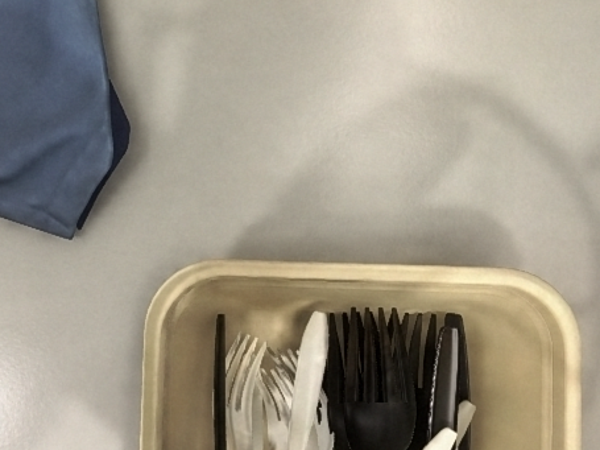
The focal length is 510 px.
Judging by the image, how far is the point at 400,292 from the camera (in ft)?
0.64

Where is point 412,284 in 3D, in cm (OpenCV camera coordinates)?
(3.9, 2.1, 19.1)

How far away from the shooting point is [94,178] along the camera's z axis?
0.20 meters

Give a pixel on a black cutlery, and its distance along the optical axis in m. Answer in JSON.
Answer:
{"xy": [439, 407], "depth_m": 0.211}

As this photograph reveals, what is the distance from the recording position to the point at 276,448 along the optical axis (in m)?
0.22

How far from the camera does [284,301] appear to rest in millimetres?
209

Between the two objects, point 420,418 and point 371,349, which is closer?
point 371,349

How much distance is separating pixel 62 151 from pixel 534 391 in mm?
207

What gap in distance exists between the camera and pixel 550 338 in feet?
0.65

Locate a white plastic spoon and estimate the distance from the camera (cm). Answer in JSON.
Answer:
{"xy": [306, 411], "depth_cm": 20.3}

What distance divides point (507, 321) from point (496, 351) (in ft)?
0.05

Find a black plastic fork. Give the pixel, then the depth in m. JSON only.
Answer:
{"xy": [381, 448], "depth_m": 0.206}

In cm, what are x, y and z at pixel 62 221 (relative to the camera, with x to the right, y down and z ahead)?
(-10.4, -0.2, 21.0)

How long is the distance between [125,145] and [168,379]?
105mm

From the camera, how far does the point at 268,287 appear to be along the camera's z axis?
188mm

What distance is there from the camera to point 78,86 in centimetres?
21.1

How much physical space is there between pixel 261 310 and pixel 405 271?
0.07 m

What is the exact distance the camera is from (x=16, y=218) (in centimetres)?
21.1
